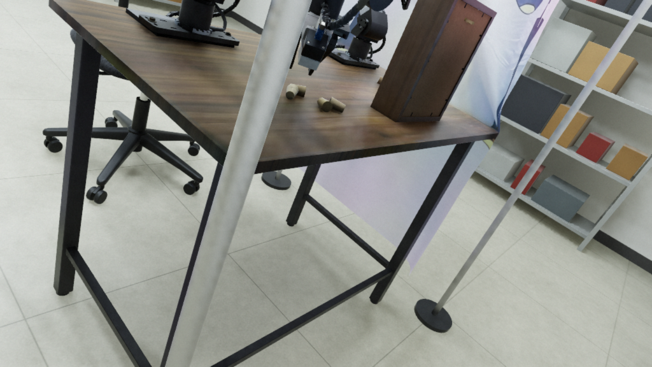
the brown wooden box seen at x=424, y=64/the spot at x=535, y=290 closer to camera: brown wooden box seen at x=424, y=64
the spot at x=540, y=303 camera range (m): 1.94
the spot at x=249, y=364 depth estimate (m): 1.10
